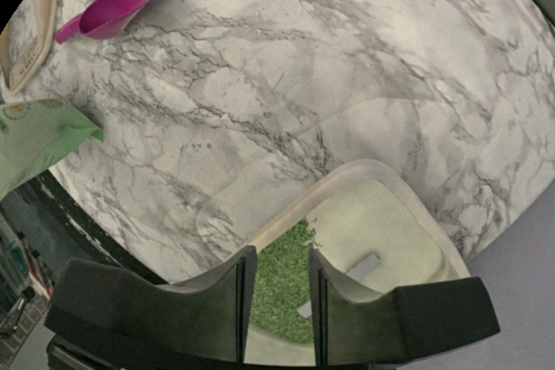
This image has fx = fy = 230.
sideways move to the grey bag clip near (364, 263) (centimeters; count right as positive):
+9.5
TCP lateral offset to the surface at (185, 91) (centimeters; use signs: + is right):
-10.8
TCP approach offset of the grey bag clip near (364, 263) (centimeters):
6.5
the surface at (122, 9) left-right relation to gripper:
left
